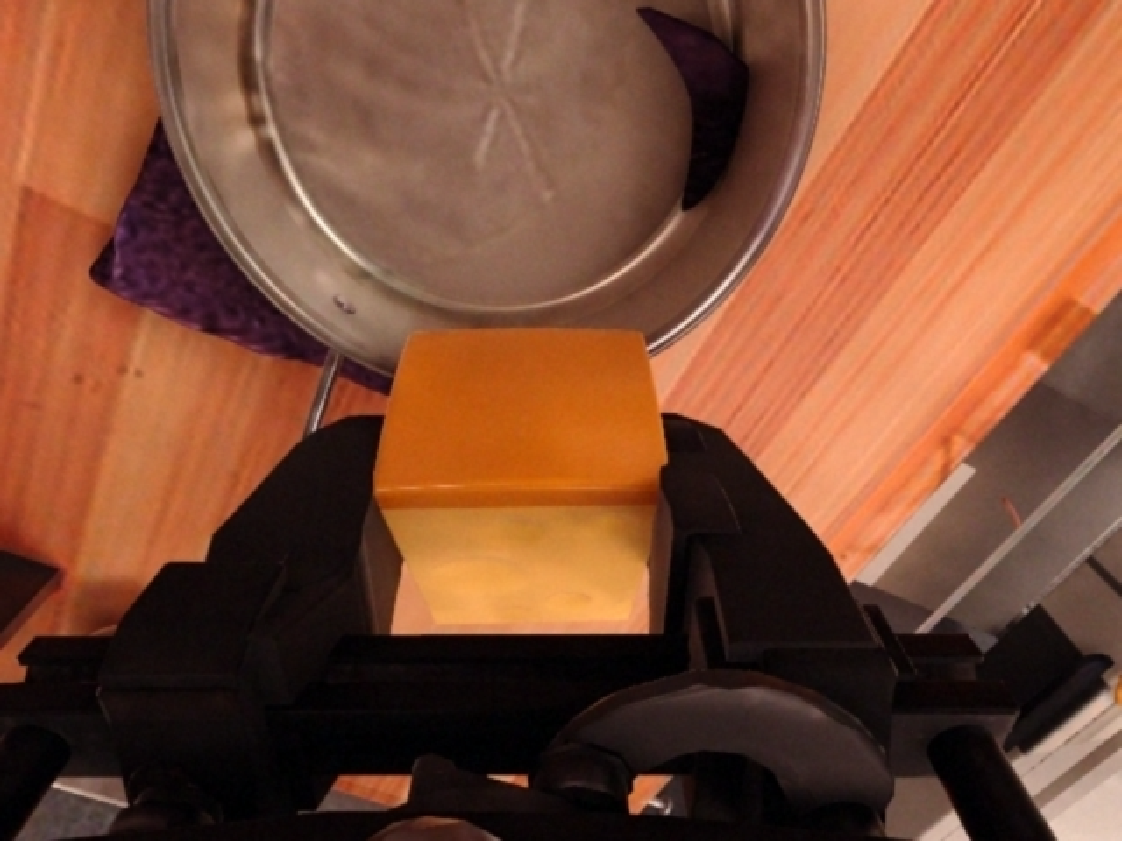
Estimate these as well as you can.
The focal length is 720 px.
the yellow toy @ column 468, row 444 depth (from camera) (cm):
9.4
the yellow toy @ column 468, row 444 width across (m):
0.036
